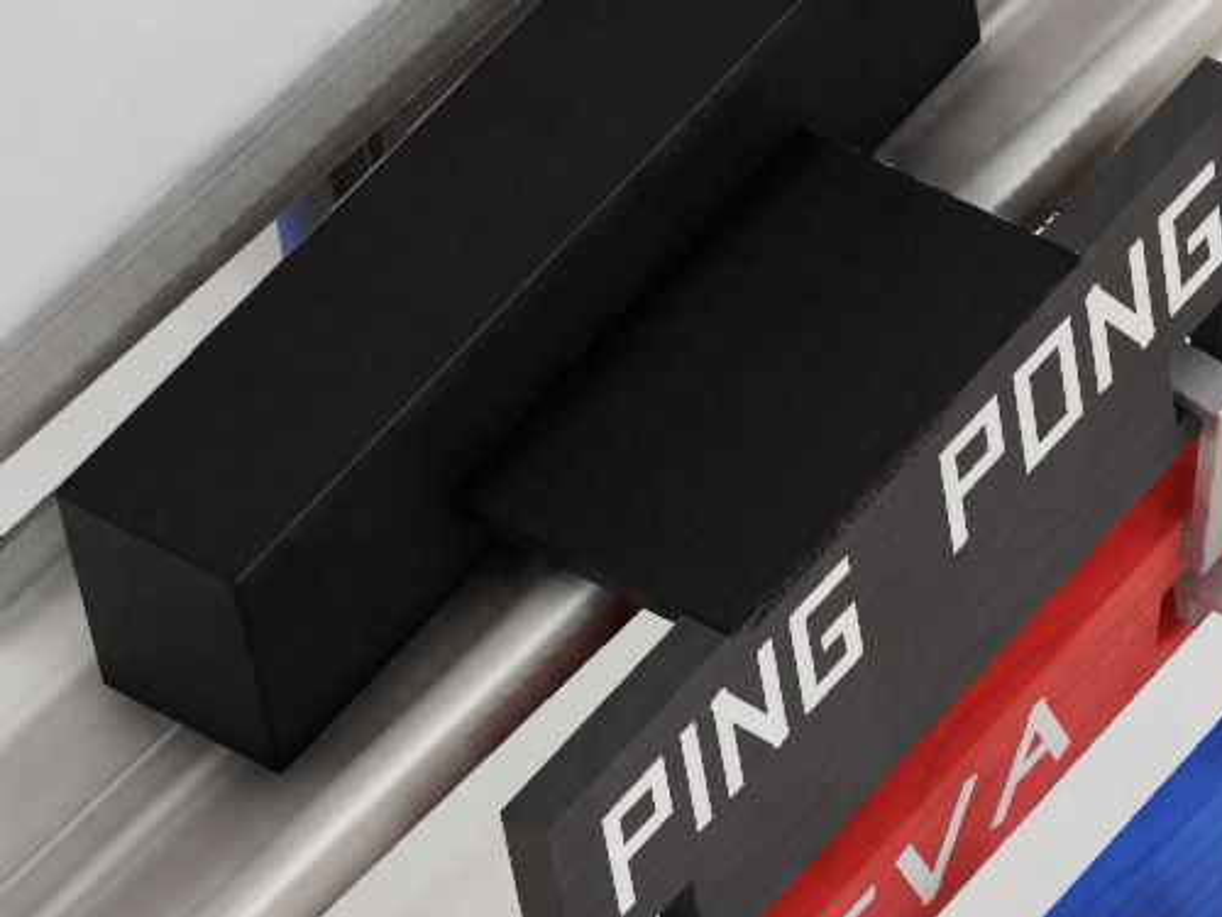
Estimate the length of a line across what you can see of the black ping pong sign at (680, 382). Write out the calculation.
Actual span ≈ 11.0 cm
Opposite edges: (406, 134), (991, 665)
Span in pixels = √((991 - 406)² + (665 - 134)²) = 790 px
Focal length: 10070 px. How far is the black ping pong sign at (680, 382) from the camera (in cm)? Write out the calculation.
Depth = focal length × actual span / span in pixels = 10070 × 11.0 / 790 = 140.2 cm
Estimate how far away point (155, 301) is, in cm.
136.6
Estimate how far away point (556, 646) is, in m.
1.347
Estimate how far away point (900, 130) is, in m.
1.416
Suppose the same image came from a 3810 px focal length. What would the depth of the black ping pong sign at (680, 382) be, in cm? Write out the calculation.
Depth = focal length × actual span / span in pixels = 3810 × 11.0 / 790 = 53.1 cm
